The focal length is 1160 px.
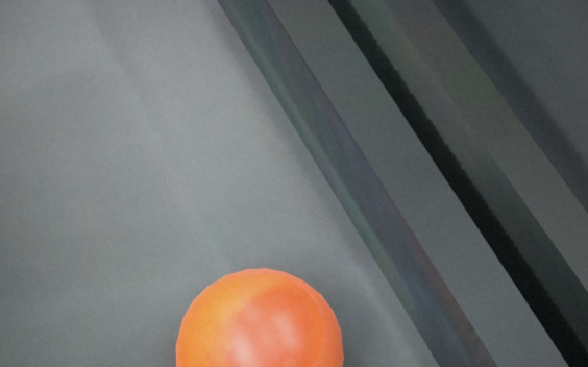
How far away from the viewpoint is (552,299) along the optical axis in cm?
51.4

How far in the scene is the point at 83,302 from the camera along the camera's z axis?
0.56 m

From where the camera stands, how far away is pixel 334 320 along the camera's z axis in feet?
1.64

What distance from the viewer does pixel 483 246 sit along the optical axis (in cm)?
48.6

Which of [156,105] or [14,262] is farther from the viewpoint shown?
[156,105]

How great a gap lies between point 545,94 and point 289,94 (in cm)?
13.8

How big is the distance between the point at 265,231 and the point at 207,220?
0.03 meters

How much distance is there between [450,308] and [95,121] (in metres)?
0.22

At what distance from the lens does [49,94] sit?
0.61m

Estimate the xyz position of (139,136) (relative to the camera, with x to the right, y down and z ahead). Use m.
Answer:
(-0.080, -0.025, 0.602)

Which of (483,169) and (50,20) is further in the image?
(50,20)

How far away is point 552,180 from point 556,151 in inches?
4.00

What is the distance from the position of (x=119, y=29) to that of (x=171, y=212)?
115 millimetres

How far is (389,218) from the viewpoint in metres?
0.51

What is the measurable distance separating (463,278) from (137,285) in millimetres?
170

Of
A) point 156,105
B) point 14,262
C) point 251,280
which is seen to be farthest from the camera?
point 156,105

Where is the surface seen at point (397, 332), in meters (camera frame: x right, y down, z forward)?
(0.049, 0.071, 0.552)

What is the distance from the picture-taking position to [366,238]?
1.855ft

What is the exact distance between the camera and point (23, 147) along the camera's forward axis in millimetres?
599

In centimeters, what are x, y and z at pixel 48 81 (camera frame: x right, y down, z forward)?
(-13.1, -5.4, 61.7)

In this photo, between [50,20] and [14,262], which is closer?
[14,262]

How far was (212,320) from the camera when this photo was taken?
48.3 centimetres

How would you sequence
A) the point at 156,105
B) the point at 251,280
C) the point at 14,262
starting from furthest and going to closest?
the point at 156,105, the point at 14,262, the point at 251,280
